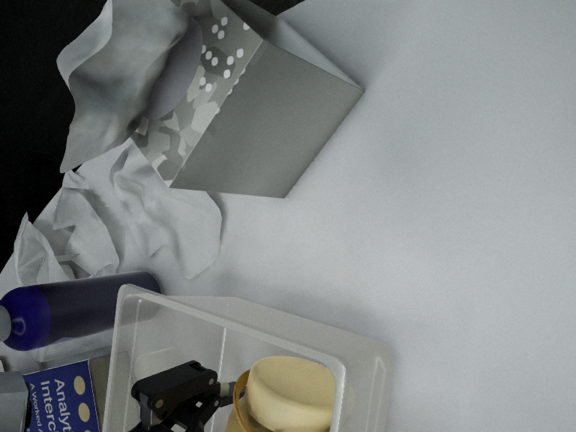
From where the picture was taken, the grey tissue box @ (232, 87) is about 29 centimetres away.
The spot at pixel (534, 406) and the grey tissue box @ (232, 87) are 27 centimetres apart.
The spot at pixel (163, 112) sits 33 centimetres from the camera.
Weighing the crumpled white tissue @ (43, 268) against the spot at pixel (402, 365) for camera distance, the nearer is the spot at pixel (402, 365).
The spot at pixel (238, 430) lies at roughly 34 centimetres from the camera.
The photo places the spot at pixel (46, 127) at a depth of 195 centimetres.
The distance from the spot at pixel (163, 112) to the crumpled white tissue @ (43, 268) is 36 centimetres.
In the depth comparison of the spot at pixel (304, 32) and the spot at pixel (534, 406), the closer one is the spot at pixel (534, 406).
